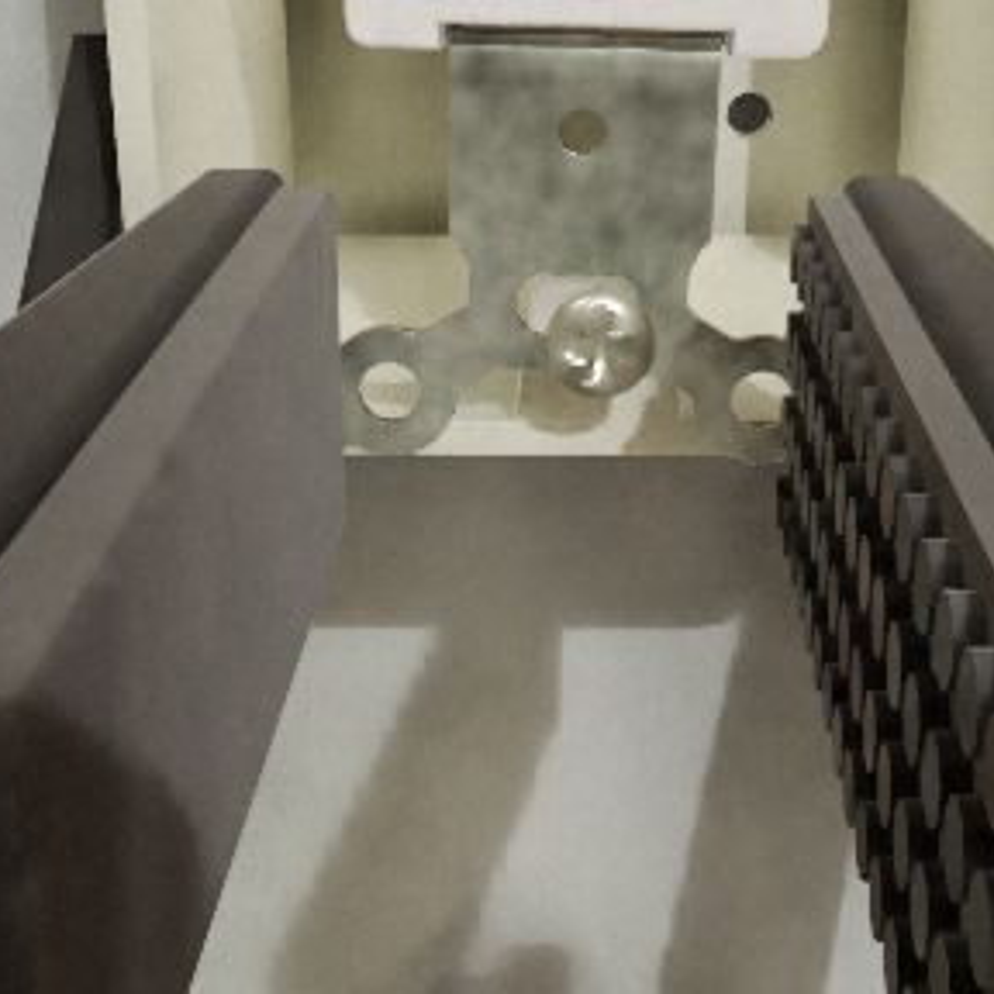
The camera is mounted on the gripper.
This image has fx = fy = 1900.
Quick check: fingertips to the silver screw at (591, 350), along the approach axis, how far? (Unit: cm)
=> 0.9
